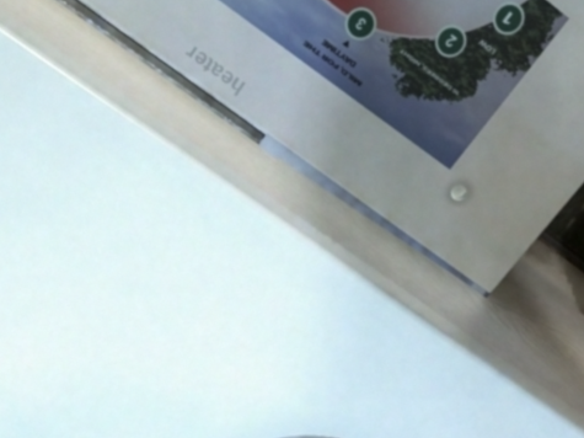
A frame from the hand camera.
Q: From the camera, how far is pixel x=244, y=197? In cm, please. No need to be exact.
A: 22 centimetres, roughly.
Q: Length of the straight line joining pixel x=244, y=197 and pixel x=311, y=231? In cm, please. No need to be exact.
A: roughly 2 centimetres
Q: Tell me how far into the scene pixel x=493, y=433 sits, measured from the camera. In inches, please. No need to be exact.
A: 9 inches or so.
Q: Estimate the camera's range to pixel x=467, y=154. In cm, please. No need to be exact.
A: Approximately 39 centimetres.
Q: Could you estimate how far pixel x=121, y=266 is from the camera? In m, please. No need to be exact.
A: Roughly 0.23 metres.
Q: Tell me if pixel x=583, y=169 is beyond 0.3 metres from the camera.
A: yes
